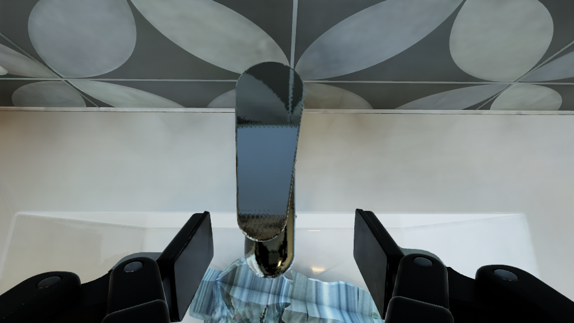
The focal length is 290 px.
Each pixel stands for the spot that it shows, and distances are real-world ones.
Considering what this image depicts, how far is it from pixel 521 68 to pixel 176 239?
0.324 meters

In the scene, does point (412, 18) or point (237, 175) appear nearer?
point (237, 175)

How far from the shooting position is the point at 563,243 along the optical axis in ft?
1.016

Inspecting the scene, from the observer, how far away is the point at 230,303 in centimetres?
31.5

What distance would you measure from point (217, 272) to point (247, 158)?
25.2 centimetres

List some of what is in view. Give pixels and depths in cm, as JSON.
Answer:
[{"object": "chrome tap handle", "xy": [261, 125], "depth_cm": 17.9}]

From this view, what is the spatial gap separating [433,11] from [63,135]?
393mm

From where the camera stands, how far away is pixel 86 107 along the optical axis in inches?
13.44

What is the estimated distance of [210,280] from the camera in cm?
34.2

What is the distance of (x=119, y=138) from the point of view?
335 mm

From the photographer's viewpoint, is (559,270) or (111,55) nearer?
(111,55)

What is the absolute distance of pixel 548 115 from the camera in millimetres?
352

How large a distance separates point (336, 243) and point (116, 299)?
0.390m

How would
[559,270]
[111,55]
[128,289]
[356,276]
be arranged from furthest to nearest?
1. [356,276]
2. [559,270]
3. [111,55]
4. [128,289]

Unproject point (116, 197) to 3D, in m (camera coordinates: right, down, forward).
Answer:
(-0.186, 0.039, 0.316)

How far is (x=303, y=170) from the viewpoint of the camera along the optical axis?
12.89 inches

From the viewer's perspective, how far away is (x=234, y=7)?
0.197m

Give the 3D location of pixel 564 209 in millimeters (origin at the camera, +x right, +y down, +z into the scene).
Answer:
(308, 53, 320)
